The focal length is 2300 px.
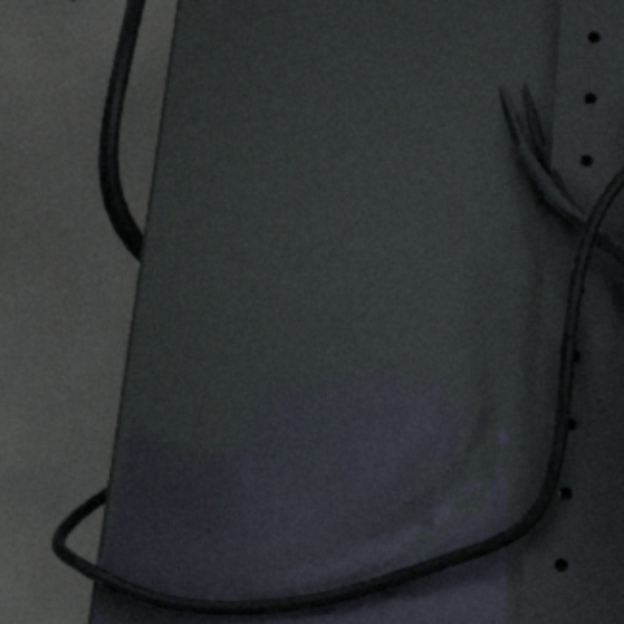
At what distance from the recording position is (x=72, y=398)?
1893 mm

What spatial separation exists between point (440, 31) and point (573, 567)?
0.722 feet

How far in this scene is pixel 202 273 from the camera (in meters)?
0.85

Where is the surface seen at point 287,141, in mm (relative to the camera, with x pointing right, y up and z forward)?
(-9, 64, 870)

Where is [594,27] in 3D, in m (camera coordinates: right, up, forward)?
(0.106, 0.106, 0.870)

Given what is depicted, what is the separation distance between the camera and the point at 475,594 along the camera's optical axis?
0.80 m

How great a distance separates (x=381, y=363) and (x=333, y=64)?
124mm

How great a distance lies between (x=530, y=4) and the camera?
2.908ft

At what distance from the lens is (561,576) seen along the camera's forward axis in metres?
0.79

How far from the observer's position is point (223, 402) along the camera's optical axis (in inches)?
32.68

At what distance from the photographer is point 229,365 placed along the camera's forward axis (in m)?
0.84

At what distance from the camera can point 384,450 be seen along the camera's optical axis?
0.82 meters

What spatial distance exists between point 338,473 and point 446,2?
194 millimetres

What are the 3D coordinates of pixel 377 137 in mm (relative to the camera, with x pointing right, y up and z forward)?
(24, 66, 868)

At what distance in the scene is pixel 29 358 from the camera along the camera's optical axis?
6.263ft
